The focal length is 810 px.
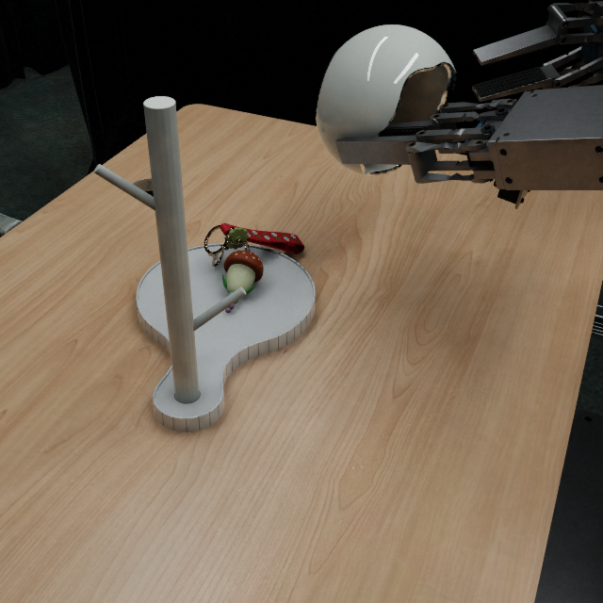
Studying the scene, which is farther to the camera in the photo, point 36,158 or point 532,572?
point 36,158

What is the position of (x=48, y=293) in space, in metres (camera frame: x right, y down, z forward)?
(-0.243, -0.008, 0.775)

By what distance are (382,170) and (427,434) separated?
26.0 centimetres

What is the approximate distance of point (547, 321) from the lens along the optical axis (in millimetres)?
757

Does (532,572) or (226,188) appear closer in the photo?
(532,572)

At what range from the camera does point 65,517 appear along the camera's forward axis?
561 mm

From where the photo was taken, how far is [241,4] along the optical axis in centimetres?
210.1

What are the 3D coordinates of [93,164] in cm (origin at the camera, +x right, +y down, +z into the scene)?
(-52.0, -34.3, 202.0)

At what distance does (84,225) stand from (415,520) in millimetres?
503

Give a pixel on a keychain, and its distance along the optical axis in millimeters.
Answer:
(244, 265), 750 millimeters

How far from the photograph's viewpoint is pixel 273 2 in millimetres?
2055

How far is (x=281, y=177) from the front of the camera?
3.210 feet

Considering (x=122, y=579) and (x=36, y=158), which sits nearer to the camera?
(x=122, y=579)

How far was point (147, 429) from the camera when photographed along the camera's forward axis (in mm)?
632

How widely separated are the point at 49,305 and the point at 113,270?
7.8 cm

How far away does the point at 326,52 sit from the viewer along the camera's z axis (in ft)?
6.768

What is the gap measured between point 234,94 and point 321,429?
1772 mm

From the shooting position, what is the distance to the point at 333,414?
650 mm

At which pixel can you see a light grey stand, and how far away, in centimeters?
(188, 325), 59.5 centimeters
